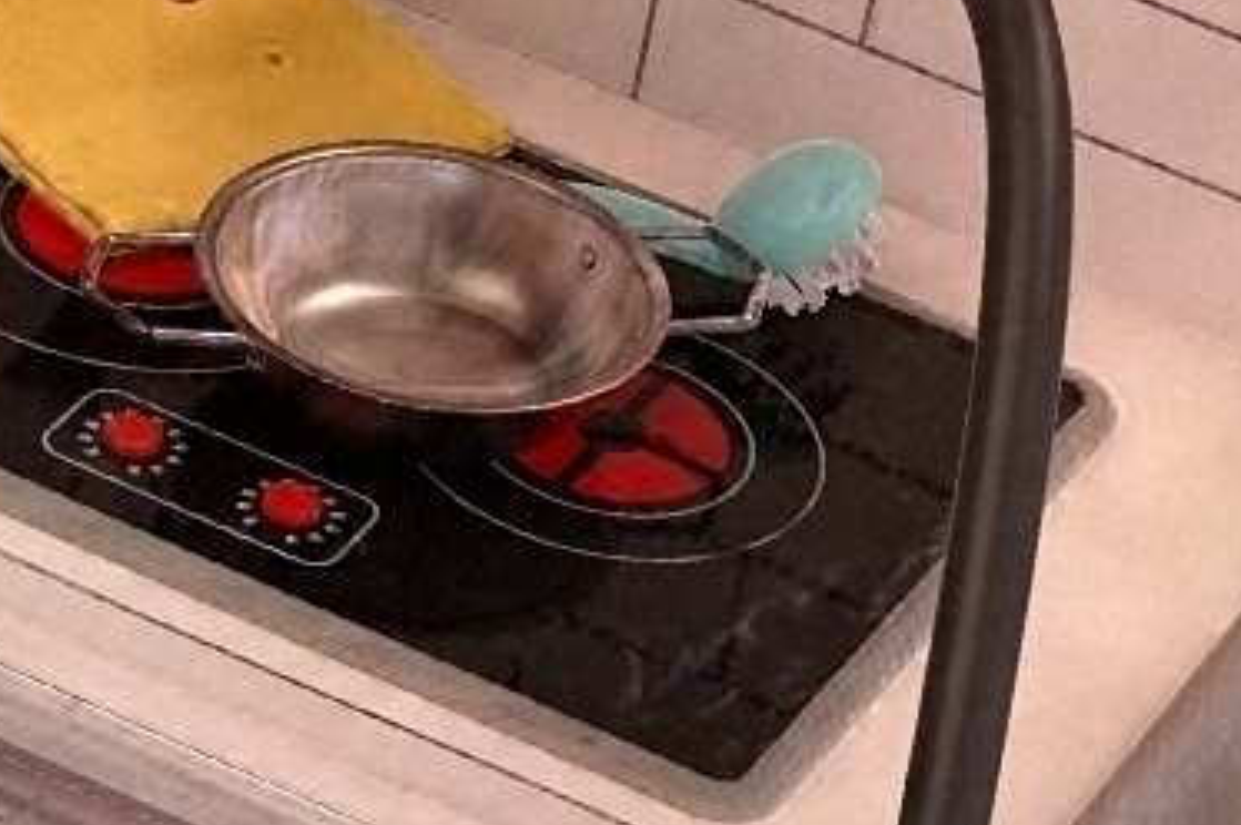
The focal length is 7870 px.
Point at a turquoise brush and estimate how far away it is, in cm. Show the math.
Pixel: (800, 231)
Endpoints: (768, 156), (861, 288)
Size in pixels = sqrt((861 - 768)^2 + (288 - 156)^2) = 161 px
True size ≈ 3.5 cm
Depth = focal length * true size / size in pixels = 7870 * 3.5 / 161 = 171.1 cm
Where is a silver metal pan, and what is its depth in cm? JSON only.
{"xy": [407, 267], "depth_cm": 166.3}
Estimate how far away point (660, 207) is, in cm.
168.4
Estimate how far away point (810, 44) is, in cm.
173.6
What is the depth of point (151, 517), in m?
1.578
